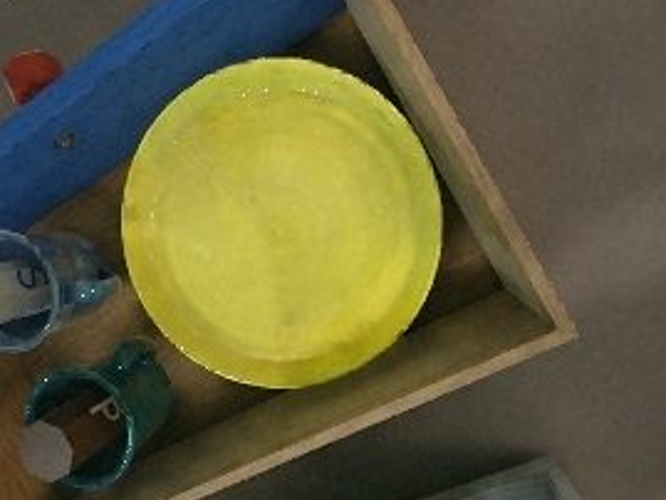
The point at column 615, row 461 vs the pepper shaker near column 45, row 451, which is nearer the lens?
the pepper shaker near column 45, row 451
What depth would a depth sensor at the camera report for the point at column 592, row 419?
32 cm
Quick one: depth of the yellow plate near column 256, row 181?
29 cm
How far does the camera sit from the point at column 273, row 243?
29 cm
